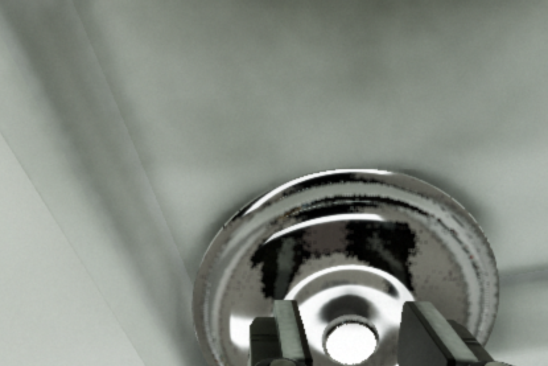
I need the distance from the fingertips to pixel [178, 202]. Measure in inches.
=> 2.4 inches
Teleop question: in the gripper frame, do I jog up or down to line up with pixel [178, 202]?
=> Up
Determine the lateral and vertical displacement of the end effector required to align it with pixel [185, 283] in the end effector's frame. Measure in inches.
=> Left 1.9 inches, up 0.0 inches
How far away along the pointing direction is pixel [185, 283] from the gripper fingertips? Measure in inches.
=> 1.4 inches
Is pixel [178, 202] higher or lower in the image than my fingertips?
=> Higher
